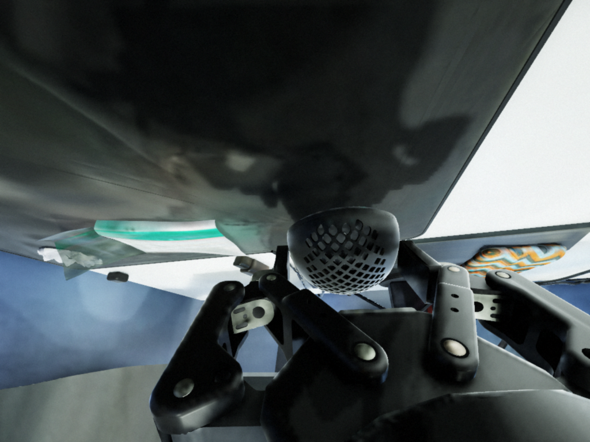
Query: Report the depth value at the surface at (x=155, y=105).
Result: 113 mm
Query: Of the surface at (x=265, y=301) and the surface at (x=450, y=304), which lies nearer to the camera?
Result: the surface at (x=450, y=304)
Query: Please verify whether the lens is less than 100 mm from the surface at (x=517, y=202). Write 1 for yes and 0 for no.
Result: 0
Query: Measure the surface at (x=517, y=202) to the surface at (x=548, y=129), straight line.
Result: 94 mm
